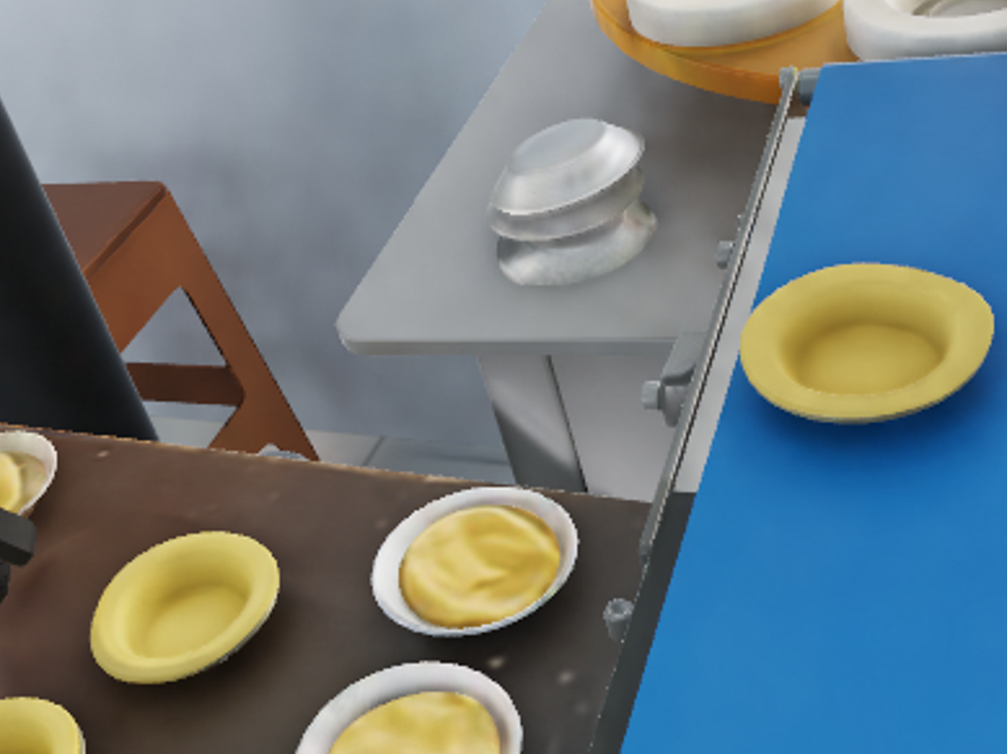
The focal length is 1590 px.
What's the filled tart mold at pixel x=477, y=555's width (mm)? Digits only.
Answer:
75
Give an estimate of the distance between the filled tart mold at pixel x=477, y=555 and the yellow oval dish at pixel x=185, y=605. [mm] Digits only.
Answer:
121
